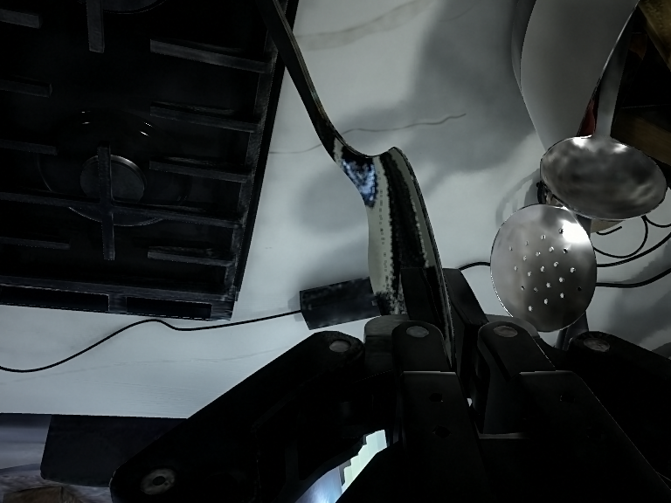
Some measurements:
| EE-frame delta to the steel skimmer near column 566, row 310 | 12.8 centimeters to the right / 9.3 centimeters down / 16.8 centimeters forward |
| tool tip to the steel ladle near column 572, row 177 along axis | 16.7 centimeters |
| the black stovetop near column 255, row 129 side-to-side offset from the gripper axis | 9.7 centimeters to the left |
